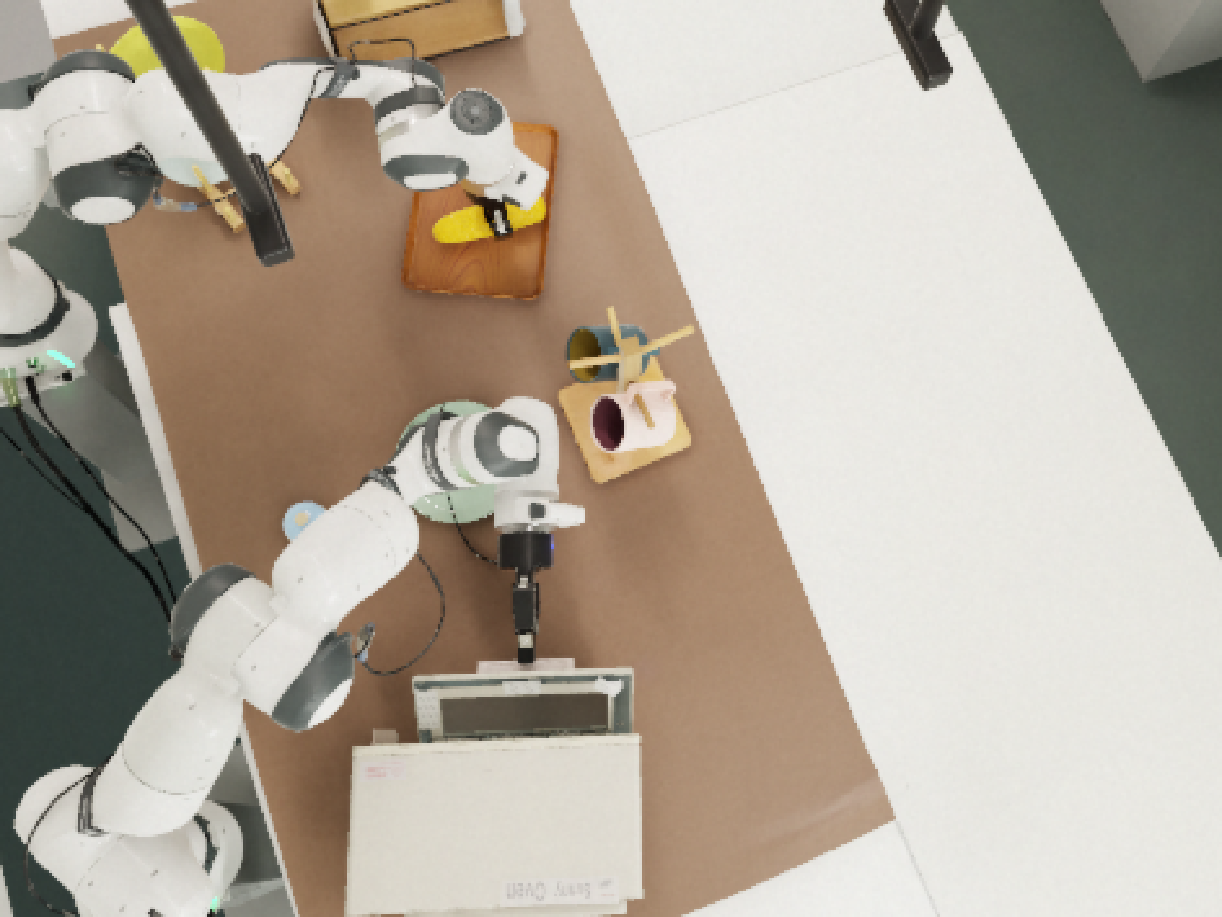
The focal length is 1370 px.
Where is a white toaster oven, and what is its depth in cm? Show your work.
Position in the image: (511, 848)
Opposite edges: (349, 798), (639, 786)
Span in pixels = √((639 − 349)² + (798 − 786)²) = 290 px
Real span ≈ 35.5 cm
Distance from the camera = focal length × real span / span in pixels = 1370 × 35.5 / 290 = 167.7 cm
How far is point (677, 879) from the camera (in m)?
1.898
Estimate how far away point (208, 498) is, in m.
1.988
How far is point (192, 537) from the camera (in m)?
1.968
